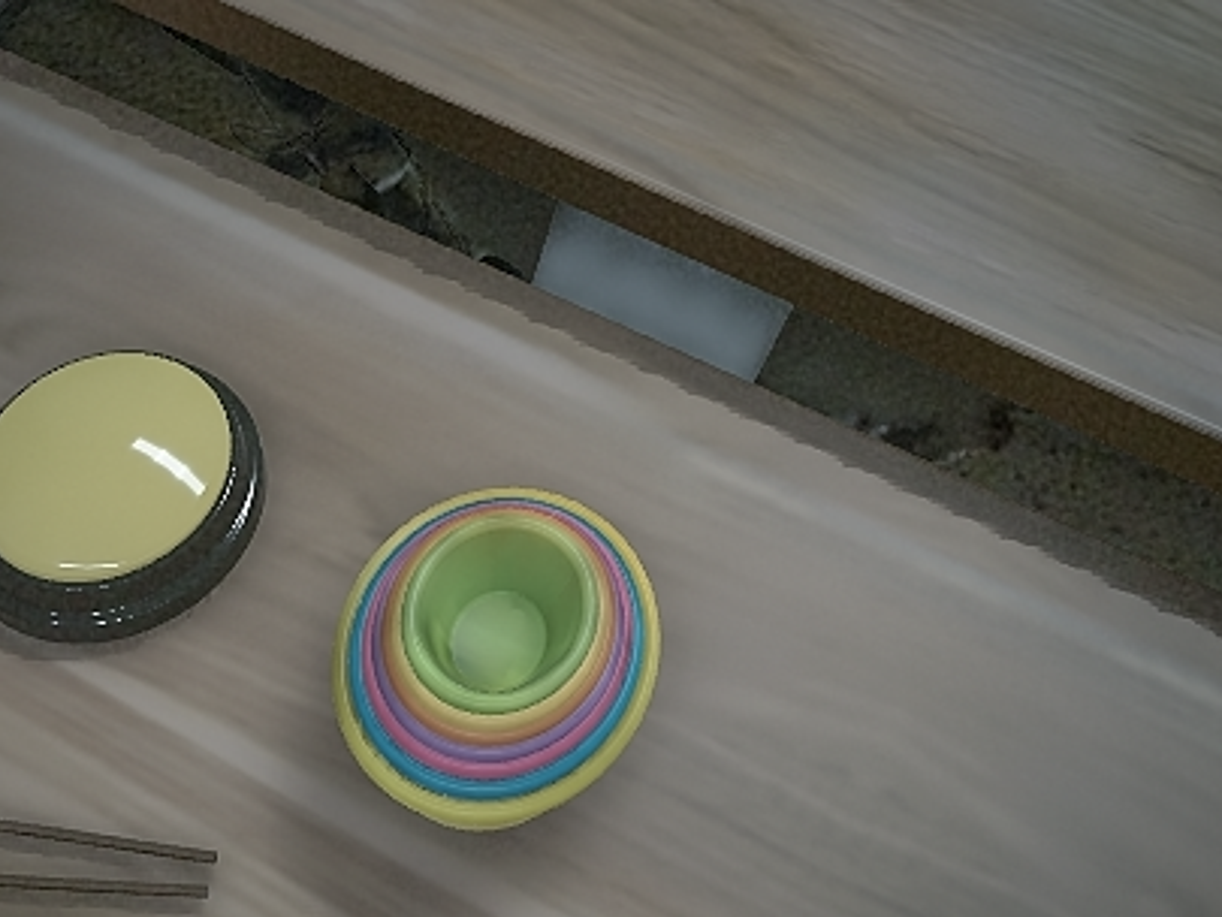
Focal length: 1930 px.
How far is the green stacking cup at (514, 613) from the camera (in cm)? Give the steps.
Physical size: about 5.2 cm
Edges: (402, 613), (600, 613)
Size in pixels = 600 - 402 = 198 px
Distance from the camera = focal length * physical size / size in pixels = 1930 * 5.2 / 198 = 50.7 cm
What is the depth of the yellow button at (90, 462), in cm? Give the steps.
Physical size: about 8.3 cm
Edges: (46, 374), (169, 621)
Size in pixels = sqrt((169 - 46)^2 + (621 - 374)^2) = 276 px
Distance from the camera = focal length * physical size / size in pixels = 1930 * 8.3 / 276 = 58.0 cm
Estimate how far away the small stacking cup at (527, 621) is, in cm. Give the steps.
Physical size: about 5.7 cm
Edges: (389, 621), (608, 621)
Size in pixels = 608 - 389 = 219 px
Distance from the camera = focal length * physical size / size in pixels = 1930 * 5.7 / 219 = 50.2 cm
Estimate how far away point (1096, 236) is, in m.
0.583
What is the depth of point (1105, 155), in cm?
59.8
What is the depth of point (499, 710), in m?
0.489
